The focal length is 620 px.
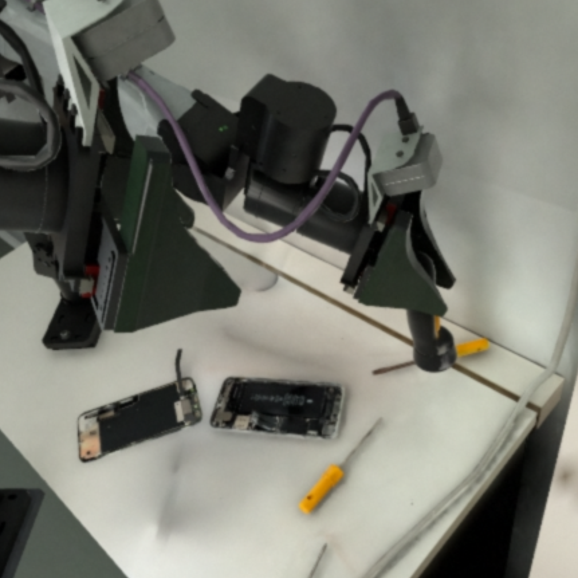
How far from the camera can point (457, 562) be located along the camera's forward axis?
686 millimetres

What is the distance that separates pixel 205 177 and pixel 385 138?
155mm

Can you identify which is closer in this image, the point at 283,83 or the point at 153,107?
the point at 283,83

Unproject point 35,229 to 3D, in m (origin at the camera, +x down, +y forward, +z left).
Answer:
(-0.031, 0.326, 0.132)

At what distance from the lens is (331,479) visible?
0.625m

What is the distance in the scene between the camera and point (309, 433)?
26.78 inches

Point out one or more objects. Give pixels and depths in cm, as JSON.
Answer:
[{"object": "black phone display", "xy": [164, 402], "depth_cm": 74.9}, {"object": "black rounded cylinder", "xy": [433, 345], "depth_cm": 62.3}]

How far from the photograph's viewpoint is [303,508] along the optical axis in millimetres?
609

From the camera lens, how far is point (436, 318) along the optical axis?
2.005ft

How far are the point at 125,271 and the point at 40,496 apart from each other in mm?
483

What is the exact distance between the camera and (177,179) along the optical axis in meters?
0.561

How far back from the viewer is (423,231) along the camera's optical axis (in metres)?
0.572

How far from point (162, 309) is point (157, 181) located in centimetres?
7.9

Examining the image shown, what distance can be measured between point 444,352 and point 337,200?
0.664 ft

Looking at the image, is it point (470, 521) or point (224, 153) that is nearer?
point (224, 153)

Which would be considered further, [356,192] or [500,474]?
[500,474]

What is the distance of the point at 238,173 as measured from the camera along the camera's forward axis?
0.552m

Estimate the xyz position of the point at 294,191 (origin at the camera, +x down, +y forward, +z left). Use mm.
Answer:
(-84, 540, -5)
